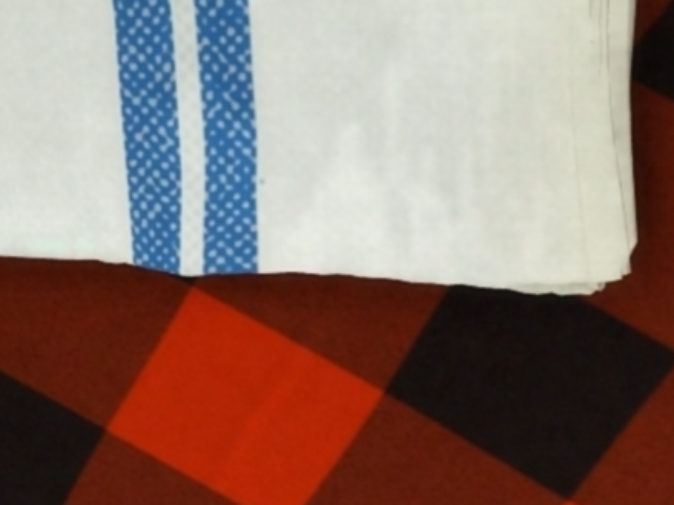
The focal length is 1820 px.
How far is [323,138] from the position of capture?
0.304 m

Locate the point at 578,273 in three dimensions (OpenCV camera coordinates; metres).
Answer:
(0.040, 0.004, 0.306)

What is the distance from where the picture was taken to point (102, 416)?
0.359 m

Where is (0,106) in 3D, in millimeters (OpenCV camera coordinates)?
(-59, -25, 315)

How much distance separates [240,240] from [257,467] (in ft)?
0.193

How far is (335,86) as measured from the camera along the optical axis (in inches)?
11.75

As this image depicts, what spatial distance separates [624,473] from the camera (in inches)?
13.30

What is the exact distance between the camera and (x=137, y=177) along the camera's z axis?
31.6 cm

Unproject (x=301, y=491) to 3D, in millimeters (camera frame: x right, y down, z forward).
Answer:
(-7, 47, 357)

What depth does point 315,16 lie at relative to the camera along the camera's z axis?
293mm

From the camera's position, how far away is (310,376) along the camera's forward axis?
34.3 centimetres

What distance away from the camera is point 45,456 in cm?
36.8

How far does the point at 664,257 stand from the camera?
31.4 centimetres
